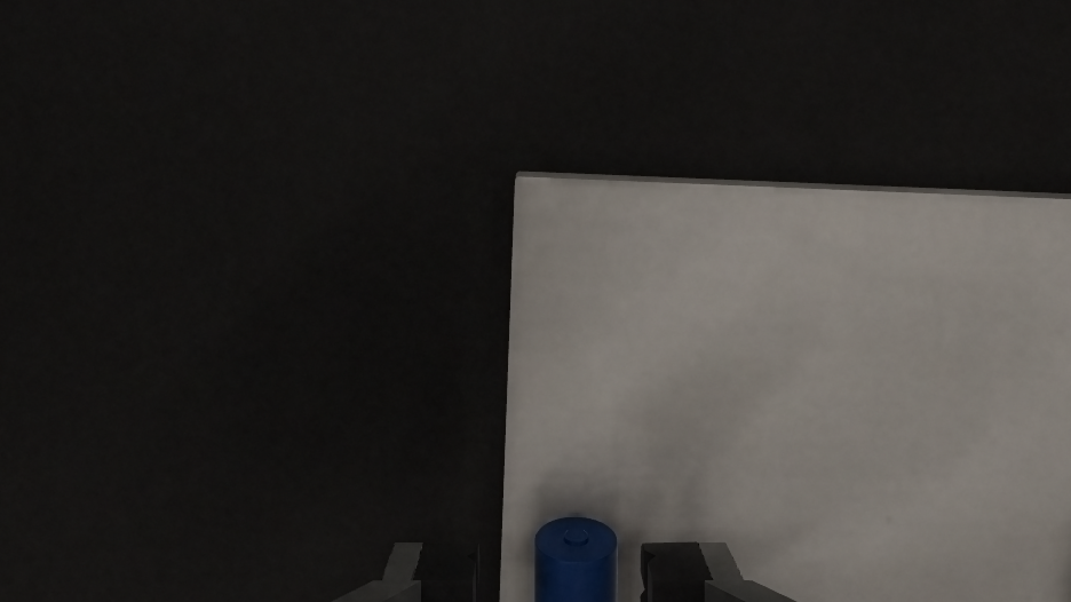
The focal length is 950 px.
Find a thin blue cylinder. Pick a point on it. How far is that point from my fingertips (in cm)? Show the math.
Where the fingertips would meet: pixel (559, 580), depth ≈ 16.8 cm
Thin blue cylinder: pixel (585, 544), depth ≈ 16.9 cm
Ahead = object depth − fingertip depth = 16.9 − 16.8 = 0.1 cm
Right of the fingertips ≈ 0.5 cm
Down from the fingertips ≈ -0.6 cm
Total distance = √(ahead² + right² + down²) = √(0.1² + 0.5² + (-0.6)²) = 0.8 cm
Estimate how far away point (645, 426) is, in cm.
17.5
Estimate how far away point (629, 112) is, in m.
0.171
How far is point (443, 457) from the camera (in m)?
0.184
